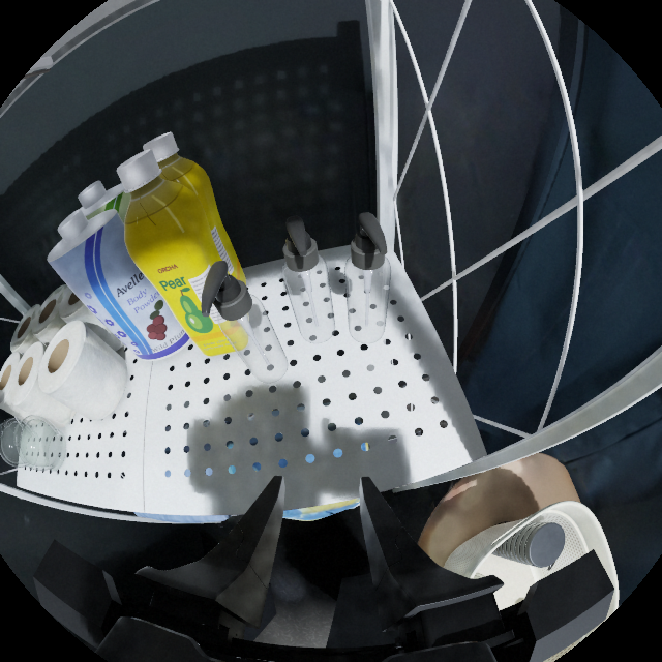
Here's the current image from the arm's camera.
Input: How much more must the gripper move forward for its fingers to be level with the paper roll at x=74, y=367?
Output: 9.2 centimeters.
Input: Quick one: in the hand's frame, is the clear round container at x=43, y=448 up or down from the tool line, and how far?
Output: Down by 9.7 centimeters.
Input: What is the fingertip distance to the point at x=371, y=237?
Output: 14.8 centimeters.
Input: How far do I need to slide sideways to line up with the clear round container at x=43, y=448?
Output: Left by 36.0 centimeters.
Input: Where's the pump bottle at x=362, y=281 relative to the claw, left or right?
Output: Right.
